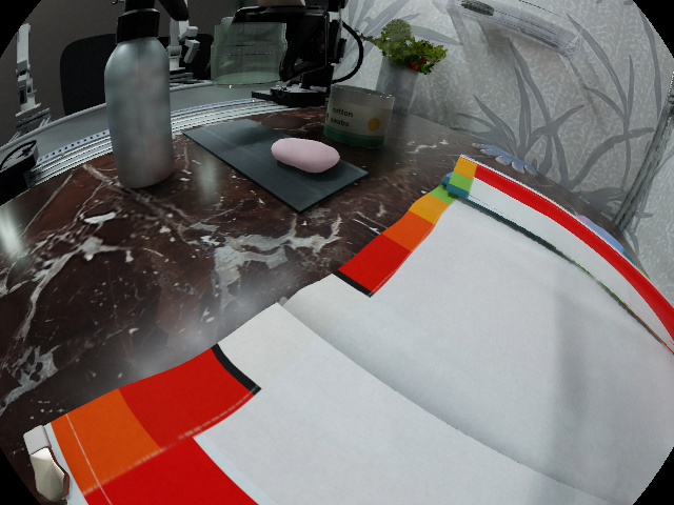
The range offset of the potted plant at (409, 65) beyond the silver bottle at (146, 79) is 0.38 m.
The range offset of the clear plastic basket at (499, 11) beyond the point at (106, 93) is 0.22 m.
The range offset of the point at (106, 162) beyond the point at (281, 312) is 0.10 m.
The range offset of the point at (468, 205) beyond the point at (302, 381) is 0.13 m.
